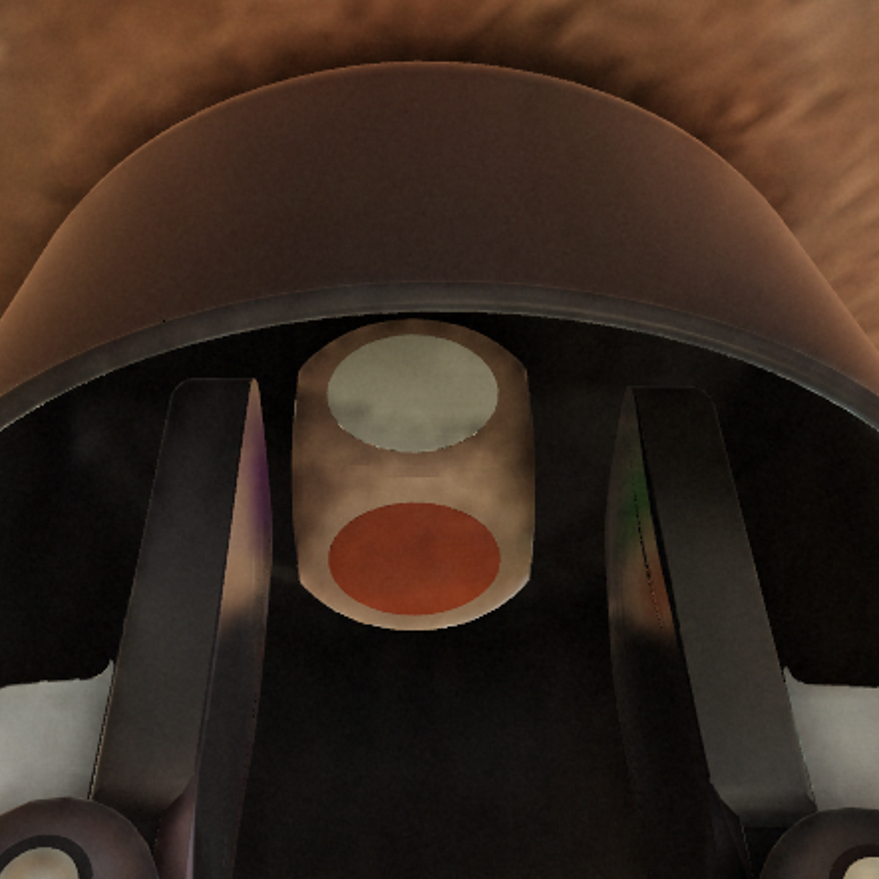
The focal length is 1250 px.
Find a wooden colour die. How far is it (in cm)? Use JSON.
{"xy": [436, 498], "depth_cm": 10.4}
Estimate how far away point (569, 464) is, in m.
0.133
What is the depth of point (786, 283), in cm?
8.3
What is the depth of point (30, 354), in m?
0.077
